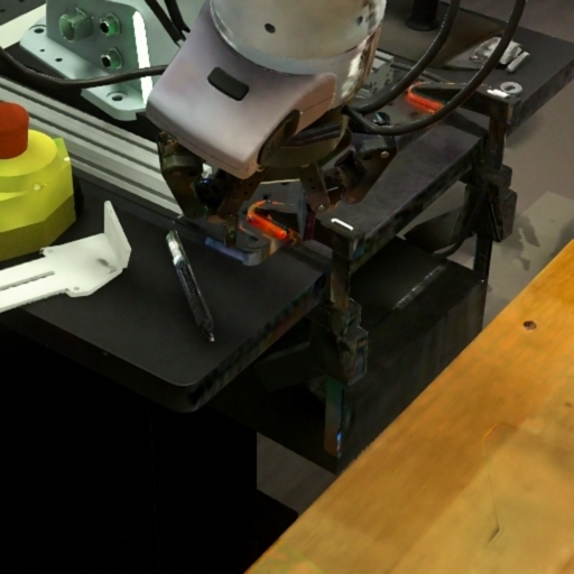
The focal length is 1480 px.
Of pixel (474,493) and the white bracket @ (83,265), which sits deeper in the scene?
A: the white bracket @ (83,265) B: pixel (474,493)

A

Quick one: depth of the pen @ (178,250)?
A: 108.3 cm B: 210.9 cm

A

In this picture, how far from the camera is pixel (72,201)?
A: 421.4 cm B: 174.0 cm C: 270.8 cm D: 111.8 cm

D

Estimate the distance between the camera and pixel (401,453).
A: 164.6 cm B: 49.5 cm C: 90.3 cm

C

How much more depth does pixel (391,494) have than pixel (517,20)?
A: 34.6 cm B: 76.0 cm C: 15.7 cm

C

